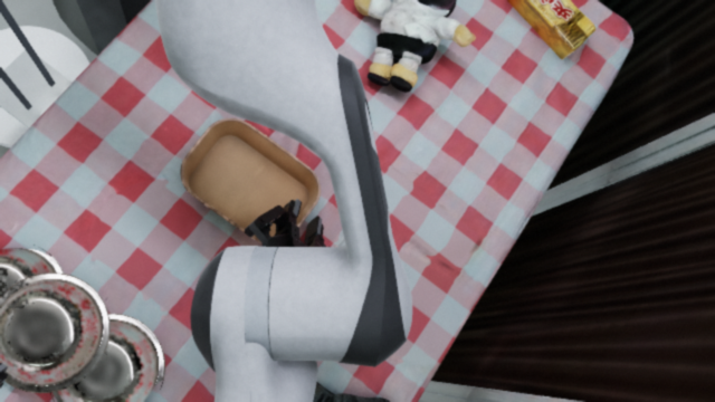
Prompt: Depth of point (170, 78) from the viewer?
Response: That's 894 millimetres.

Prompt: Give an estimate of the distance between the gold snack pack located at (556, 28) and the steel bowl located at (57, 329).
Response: About 764 millimetres, straight-line.

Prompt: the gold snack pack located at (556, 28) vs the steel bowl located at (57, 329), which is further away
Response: The gold snack pack is deeper.

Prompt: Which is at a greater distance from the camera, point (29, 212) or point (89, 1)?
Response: The more distant is point (89, 1).

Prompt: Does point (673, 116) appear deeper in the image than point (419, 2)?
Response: yep

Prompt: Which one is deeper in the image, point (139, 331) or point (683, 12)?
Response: I'd go with point (683, 12).

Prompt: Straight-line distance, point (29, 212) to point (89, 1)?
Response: Straight line: 541 millimetres.

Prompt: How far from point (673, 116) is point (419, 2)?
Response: 470 millimetres

